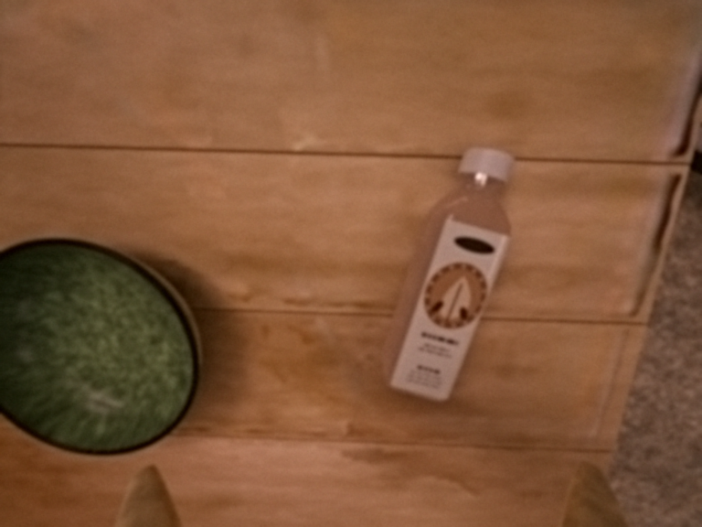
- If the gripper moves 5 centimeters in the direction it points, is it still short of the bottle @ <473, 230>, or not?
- yes
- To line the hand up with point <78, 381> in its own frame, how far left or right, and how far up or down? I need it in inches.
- You'd move 11.1 inches left and 3.0 inches down.
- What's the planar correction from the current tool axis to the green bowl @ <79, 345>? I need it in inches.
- Shift 11.0 inches left and 1.6 inches down.
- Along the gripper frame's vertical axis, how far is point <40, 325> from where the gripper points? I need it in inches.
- You'd move 0.6 inches down.
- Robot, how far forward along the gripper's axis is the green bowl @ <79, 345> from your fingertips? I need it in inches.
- Still 5.8 inches.
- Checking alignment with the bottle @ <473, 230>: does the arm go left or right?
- It's right for the bottle @ <473, 230>.
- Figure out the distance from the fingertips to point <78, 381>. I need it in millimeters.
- 325 millimeters, roughly.
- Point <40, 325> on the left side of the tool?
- yes
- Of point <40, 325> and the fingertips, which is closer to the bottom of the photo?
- The fingertips are closer to the bottom edge than point <40, 325>.
